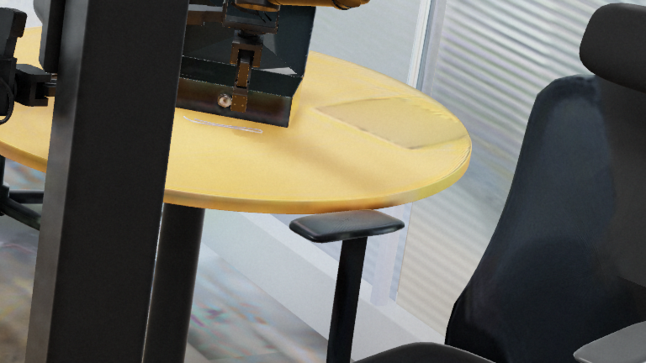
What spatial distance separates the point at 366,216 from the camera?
12.966 ft

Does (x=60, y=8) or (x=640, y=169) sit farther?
(x=640, y=169)

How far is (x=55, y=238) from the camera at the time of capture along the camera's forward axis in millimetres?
3526

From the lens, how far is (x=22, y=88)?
3.837m

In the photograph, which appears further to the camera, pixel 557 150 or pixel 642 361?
pixel 557 150

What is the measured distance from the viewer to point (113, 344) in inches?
140.22

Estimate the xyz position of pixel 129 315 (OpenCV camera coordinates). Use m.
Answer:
(-0.294, 0.203, 3.552)

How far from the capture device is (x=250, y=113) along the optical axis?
4.295 meters

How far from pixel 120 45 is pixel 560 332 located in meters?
1.043

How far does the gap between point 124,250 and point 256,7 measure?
0.717 meters

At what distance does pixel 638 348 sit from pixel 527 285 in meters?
0.514

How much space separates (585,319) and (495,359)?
179 millimetres

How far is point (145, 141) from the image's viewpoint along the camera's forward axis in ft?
11.348

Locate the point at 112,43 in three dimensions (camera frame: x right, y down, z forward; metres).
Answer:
(-0.305, -0.200, 3.391)

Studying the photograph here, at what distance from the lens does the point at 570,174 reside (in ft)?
13.503

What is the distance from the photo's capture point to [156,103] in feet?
11.296

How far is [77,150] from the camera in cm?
343.6

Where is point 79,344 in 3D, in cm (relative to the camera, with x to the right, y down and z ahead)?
(-36.8, 24.6, 354.5)

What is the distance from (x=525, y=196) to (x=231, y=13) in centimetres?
70.4

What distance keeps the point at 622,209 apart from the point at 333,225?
21.22 inches
